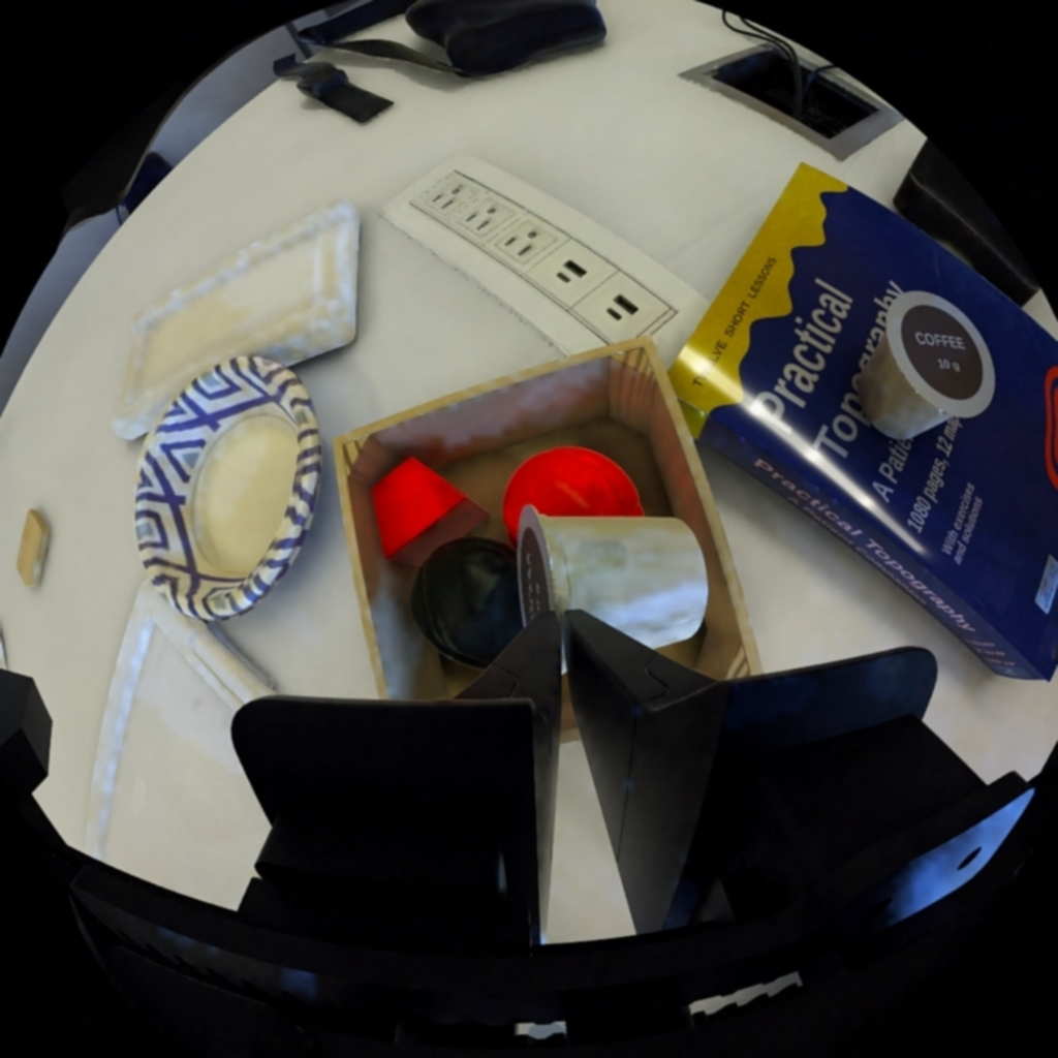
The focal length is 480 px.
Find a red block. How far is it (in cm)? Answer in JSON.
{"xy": [417, 498], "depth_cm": 19.2}
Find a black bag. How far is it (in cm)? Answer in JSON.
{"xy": [506, 45], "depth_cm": 27.0}
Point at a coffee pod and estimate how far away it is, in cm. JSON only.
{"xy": [919, 356], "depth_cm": 11.9}
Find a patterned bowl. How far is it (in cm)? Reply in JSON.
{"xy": [252, 437], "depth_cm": 26.3}
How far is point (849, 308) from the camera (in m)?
0.170
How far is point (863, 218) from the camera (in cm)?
17.4
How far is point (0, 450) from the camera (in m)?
0.375
